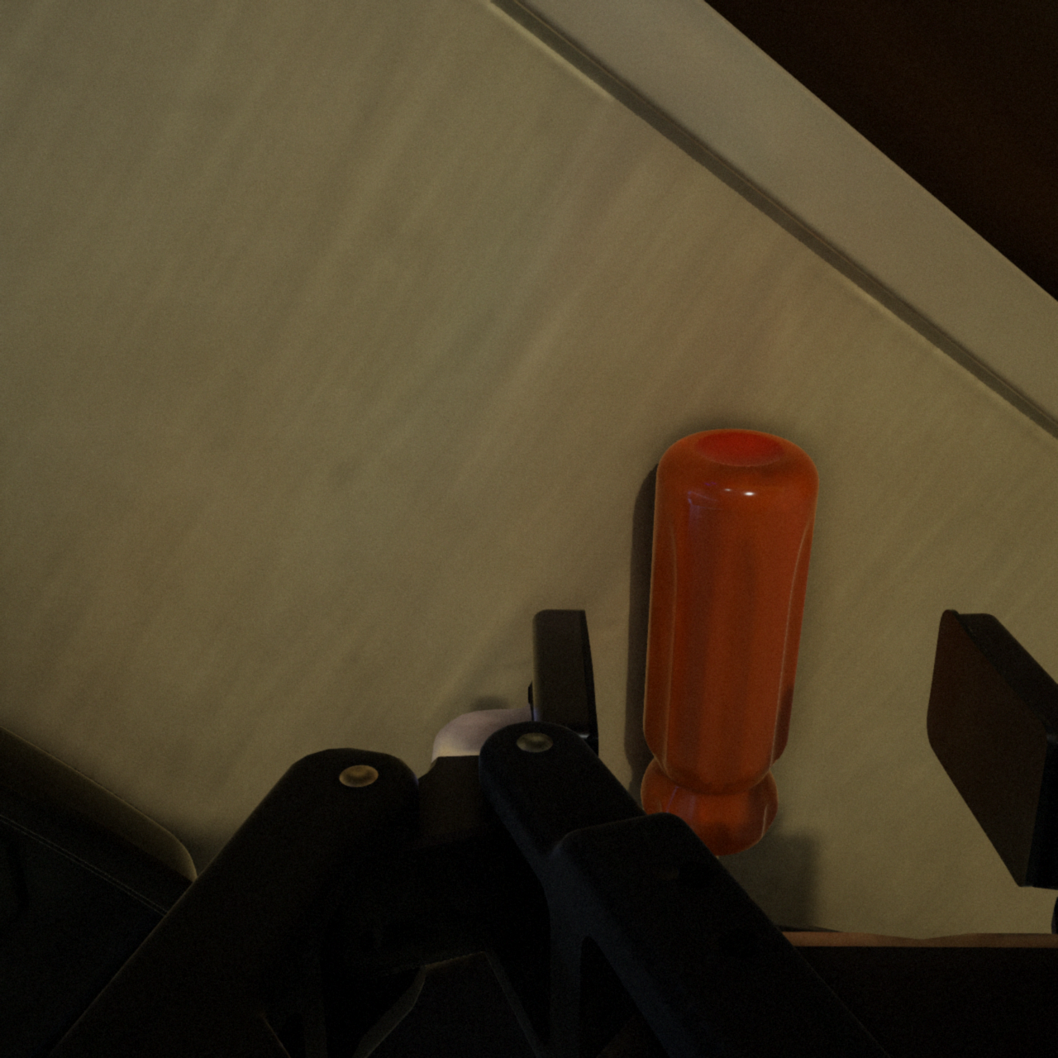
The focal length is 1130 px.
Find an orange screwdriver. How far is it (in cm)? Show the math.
Position in the image: (720, 722)
Edges: (648, 633), (798, 652)
Apparent size = sqrt((798 - 648)**2 + (652 - 633)**2) = 151 px
Actual size ~ 2.9 cm
Distance = focal length * actual size / apparent size = 1130 * 2.9 / 151 = 21.7 cm
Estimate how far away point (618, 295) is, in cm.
20.6
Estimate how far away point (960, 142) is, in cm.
52.0
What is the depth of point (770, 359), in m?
0.217
